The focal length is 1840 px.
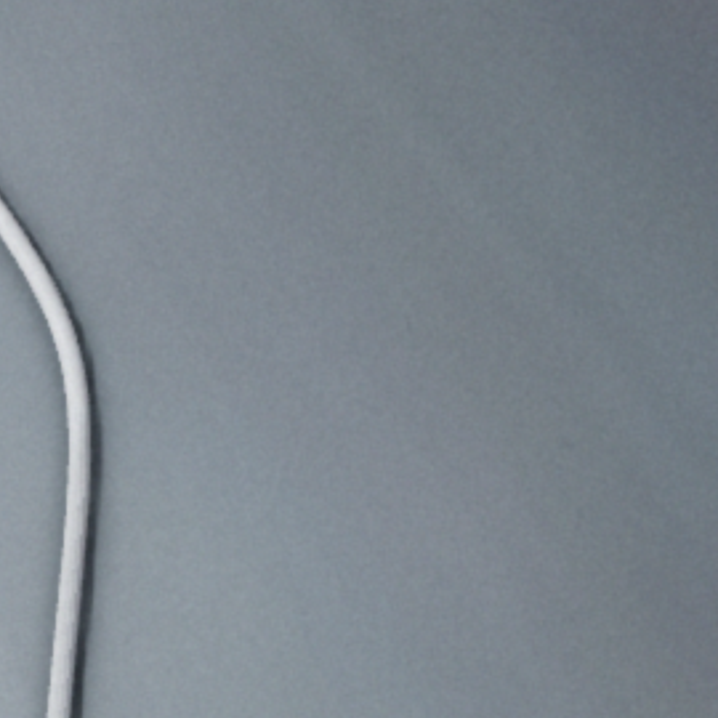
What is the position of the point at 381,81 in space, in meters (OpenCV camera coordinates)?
(0.008, -0.099, 0.658)

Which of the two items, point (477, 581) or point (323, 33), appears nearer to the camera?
point (477, 581)

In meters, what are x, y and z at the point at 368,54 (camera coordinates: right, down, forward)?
(0.003, -0.109, 0.662)

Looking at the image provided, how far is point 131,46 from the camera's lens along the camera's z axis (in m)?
0.661

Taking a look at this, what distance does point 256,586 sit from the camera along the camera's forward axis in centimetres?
59.3

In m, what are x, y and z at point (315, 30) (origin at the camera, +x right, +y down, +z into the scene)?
(-0.016, -0.119, 0.665)

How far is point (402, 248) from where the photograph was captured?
0.636 meters

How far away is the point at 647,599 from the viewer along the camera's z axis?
59.5cm

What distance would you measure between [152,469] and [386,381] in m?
0.084

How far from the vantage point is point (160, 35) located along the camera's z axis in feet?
2.174

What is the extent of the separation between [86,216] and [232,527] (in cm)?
12.3

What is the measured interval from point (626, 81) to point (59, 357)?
0.734ft

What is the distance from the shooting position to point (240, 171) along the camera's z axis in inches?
25.37

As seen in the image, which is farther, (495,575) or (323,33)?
(323,33)

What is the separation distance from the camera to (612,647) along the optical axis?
0.589 m

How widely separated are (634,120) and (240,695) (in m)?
0.244

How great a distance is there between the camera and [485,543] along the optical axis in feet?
1.968

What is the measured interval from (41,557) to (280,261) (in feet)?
0.426

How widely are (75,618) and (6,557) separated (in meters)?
0.033

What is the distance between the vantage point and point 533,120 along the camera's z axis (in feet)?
2.147
